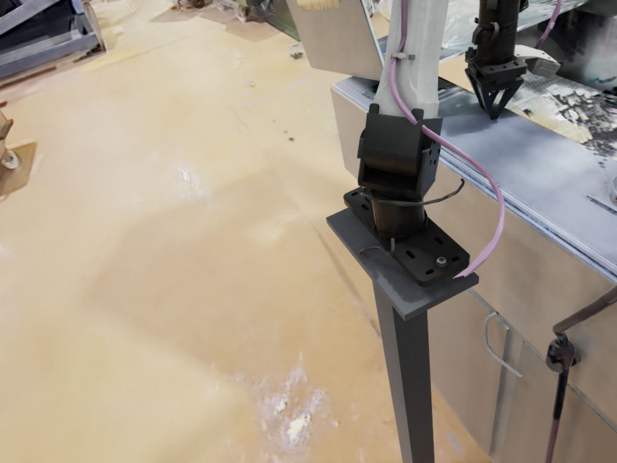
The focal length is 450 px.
Compared with the surface at x=434, y=380, is the surface at x=548, y=2 farther from the camera? Return a boolean.
false
is the surface at x=607, y=21 behind the surface at x=566, y=437 depth-wise
Return a boolean.
true
Which is at less depth: the surface at x=490, y=146 or the surface at x=391, y=260?
the surface at x=391, y=260
How far off is the surface at x=607, y=21 from the surface at x=391, y=260 (mm)?
approx. 864 mm
